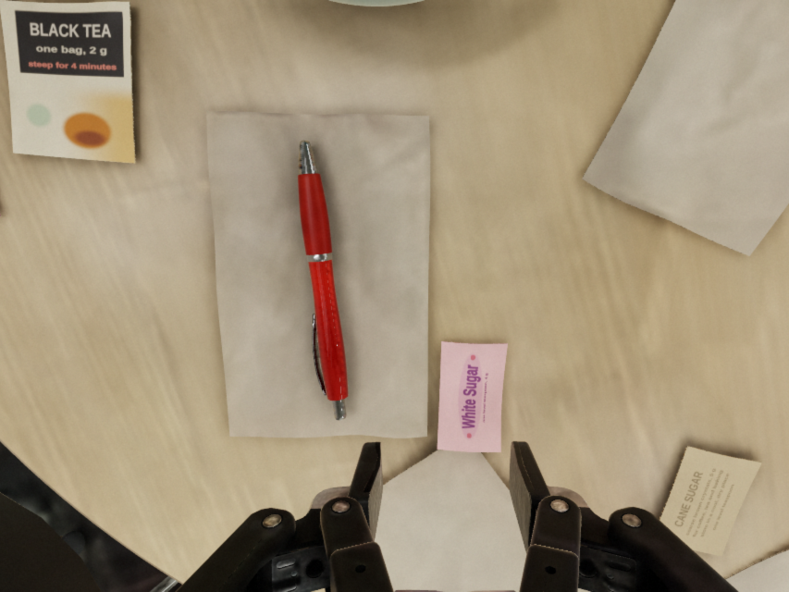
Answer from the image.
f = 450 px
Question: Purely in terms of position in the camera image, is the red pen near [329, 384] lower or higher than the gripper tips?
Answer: higher

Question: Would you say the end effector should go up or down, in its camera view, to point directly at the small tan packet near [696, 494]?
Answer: down

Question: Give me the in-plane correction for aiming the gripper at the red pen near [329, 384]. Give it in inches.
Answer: 2.2 inches left and 0.5 inches up

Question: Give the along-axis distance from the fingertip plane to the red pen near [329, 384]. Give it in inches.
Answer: 1.9 inches

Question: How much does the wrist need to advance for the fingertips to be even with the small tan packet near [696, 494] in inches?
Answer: 2.4 inches

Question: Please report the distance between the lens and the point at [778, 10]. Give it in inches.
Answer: 8.1 inches

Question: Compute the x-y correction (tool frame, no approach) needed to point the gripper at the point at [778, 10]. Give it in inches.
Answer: 6.0 inches right and 7.3 inches up

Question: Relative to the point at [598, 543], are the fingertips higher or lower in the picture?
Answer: higher

